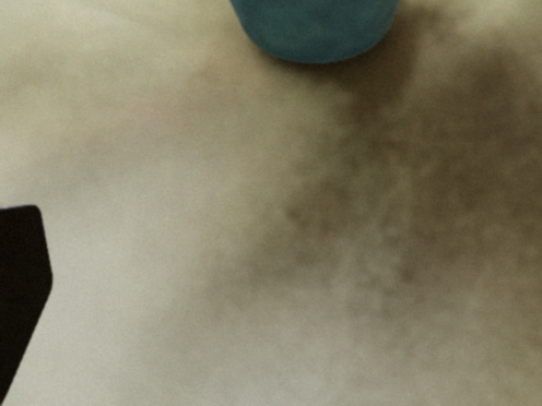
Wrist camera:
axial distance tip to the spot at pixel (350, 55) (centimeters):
15.3
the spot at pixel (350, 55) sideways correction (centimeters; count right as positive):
+0.2
